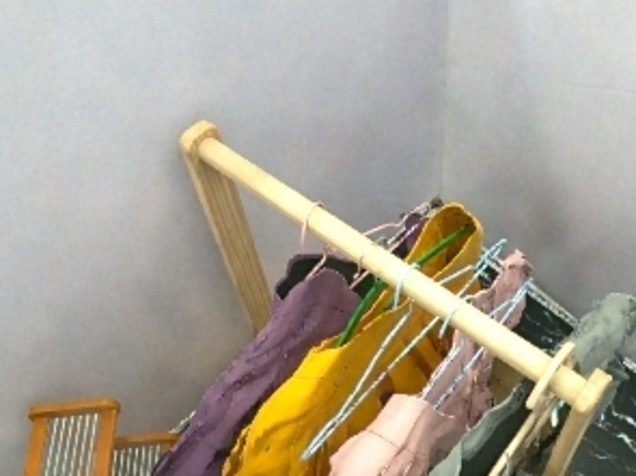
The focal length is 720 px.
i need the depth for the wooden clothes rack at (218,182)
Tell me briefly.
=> Looks like 91.9cm.
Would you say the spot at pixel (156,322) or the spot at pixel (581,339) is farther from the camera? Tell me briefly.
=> the spot at pixel (156,322)
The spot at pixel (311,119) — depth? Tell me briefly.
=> I'd estimate 105.2cm.
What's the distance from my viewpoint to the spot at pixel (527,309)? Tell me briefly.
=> About 132.1cm from the camera.
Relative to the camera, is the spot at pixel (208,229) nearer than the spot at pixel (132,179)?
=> No
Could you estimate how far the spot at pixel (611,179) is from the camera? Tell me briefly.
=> Maybe 98.0cm.
